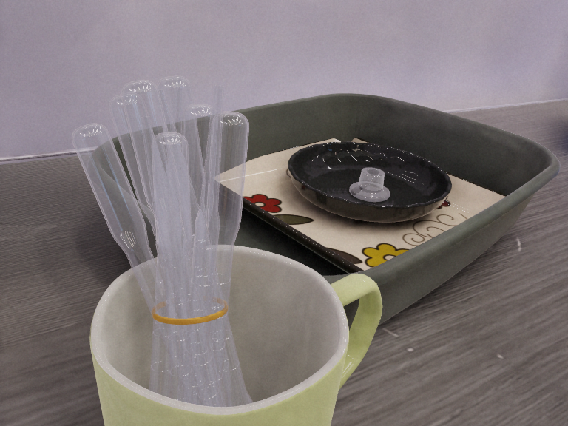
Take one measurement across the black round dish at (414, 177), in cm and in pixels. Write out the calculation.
Real size ≈ 14.5 cm
Edges: (288, 168), (447, 196)
Size in pixels = √((447 - 288)² + (196 - 168)²) = 161 px
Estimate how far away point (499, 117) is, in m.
0.81
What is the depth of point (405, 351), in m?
0.31
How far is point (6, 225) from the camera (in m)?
0.40
